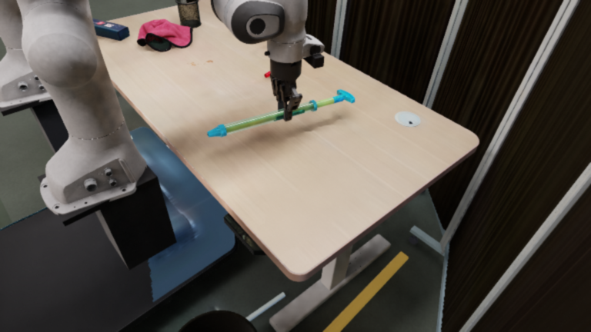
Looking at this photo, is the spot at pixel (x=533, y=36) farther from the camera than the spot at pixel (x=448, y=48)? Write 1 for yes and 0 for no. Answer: 0
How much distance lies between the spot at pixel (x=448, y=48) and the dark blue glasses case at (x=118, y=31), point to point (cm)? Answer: 123 cm
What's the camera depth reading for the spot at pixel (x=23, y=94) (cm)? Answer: 107 cm
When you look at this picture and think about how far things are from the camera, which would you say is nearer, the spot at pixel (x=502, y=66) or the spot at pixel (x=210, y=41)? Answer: the spot at pixel (x=502, y=66)
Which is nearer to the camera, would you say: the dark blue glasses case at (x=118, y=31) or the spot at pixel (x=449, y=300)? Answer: the spot at pixel (x=449, y=300)
